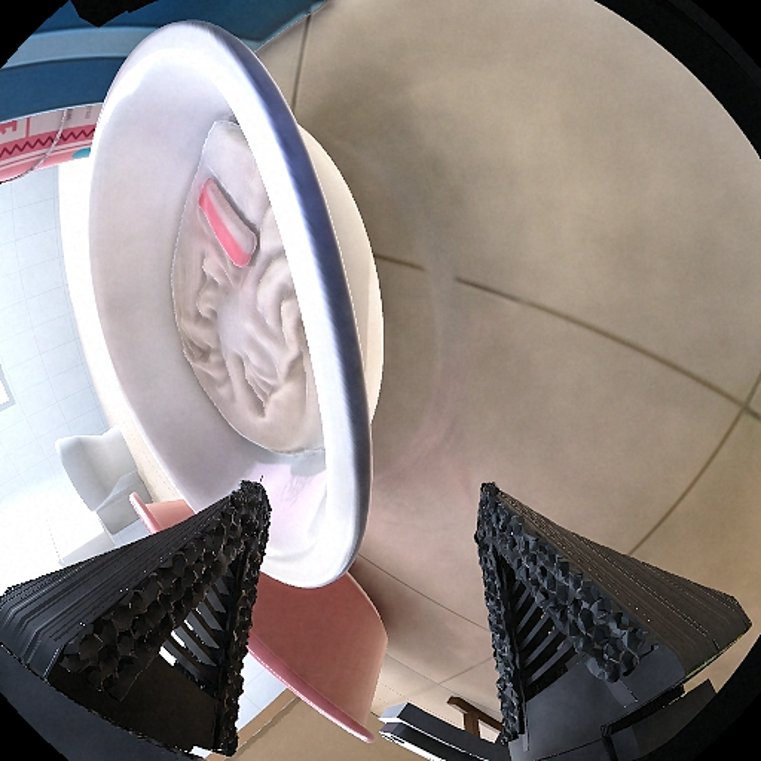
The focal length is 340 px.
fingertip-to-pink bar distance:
22.3 cm
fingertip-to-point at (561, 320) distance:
11.8 cm
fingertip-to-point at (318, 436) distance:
14.2 cm
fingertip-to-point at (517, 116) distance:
17.1 cm
